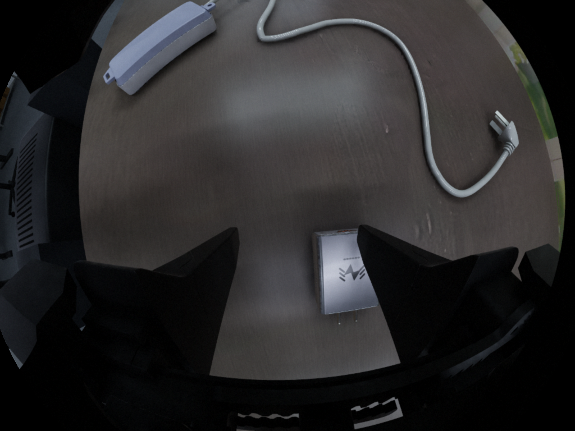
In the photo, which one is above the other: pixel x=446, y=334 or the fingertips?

the fingertips

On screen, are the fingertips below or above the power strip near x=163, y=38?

below

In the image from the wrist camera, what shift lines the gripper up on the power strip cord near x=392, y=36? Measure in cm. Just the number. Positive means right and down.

(10.7, -16.8)

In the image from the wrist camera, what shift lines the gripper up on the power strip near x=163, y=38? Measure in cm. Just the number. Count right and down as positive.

(-11.5, -15.1)

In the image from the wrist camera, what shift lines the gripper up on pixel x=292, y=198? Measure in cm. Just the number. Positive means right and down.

(-0.2, -0.5)

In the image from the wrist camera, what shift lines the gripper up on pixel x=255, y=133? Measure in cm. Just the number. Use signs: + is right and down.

(-2.9, -5.0)

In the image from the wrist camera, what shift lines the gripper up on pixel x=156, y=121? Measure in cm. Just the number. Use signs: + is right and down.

(-12.0, -7.0)

